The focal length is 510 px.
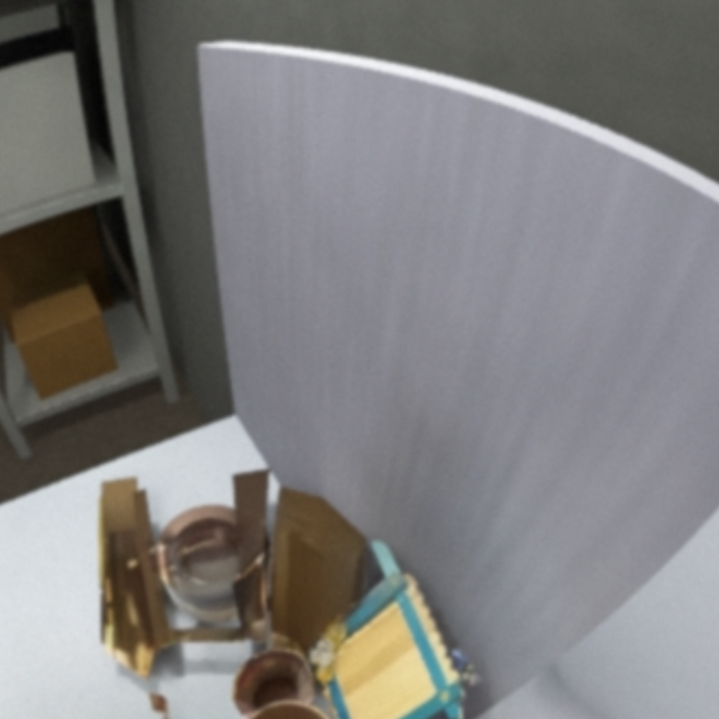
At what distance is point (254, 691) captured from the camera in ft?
1.374

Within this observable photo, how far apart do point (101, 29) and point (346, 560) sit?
0.880 metres

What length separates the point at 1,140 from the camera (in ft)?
2.288

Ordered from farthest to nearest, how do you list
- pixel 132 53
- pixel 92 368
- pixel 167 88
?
pixel 92 368 > pixel 132 53 > pixel 167 88

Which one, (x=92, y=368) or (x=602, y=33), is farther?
(x=92, y=368)

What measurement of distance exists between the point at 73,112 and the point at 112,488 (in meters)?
0.683

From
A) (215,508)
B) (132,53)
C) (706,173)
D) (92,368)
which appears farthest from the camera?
(92,368)

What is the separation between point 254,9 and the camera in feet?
1.201

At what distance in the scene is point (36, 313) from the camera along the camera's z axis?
1.013 meters

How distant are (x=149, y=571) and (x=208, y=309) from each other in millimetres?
463

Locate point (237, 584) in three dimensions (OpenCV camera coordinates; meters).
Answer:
(-0.118, 0.219, 0.452)

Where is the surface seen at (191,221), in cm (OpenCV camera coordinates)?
(-25.2, -21.7, 73.7)

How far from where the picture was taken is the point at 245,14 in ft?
1.249

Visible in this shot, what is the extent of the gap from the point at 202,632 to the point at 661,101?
0.503m

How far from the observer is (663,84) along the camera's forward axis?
146mm

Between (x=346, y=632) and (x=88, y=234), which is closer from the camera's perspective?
(x=346, y=632)

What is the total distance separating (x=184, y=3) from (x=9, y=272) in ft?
3.061

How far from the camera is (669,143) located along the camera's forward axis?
0.505 feet

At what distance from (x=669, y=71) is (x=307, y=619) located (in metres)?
0.455

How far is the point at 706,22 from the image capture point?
12.1 cm

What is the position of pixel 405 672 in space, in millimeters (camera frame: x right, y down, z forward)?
(39, 226, 323)

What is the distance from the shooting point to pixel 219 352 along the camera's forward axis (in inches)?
32.68

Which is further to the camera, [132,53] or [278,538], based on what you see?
[132,53]
